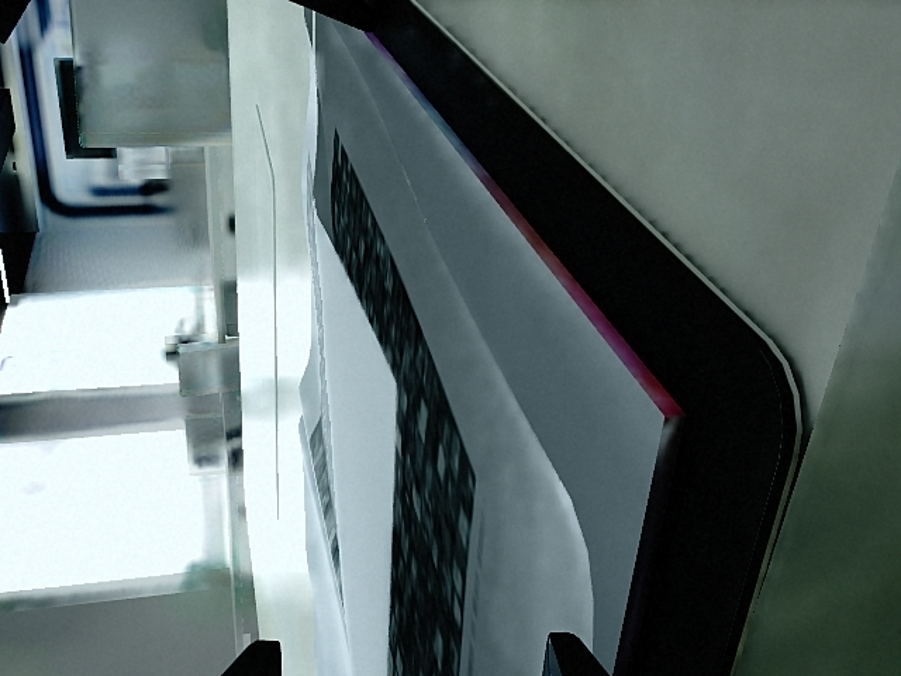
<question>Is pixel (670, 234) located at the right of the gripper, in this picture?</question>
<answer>Yes.</answer>
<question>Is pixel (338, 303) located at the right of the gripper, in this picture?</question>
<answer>No.</answer>
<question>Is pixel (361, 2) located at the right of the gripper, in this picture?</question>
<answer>No.</answer>
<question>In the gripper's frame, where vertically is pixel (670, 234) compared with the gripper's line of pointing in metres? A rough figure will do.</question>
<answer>0.04 up</answer>
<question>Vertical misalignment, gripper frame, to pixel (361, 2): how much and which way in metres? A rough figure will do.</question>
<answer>0.05 up</answer>
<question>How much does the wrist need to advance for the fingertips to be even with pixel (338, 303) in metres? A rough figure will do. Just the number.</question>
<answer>0.05</answer>
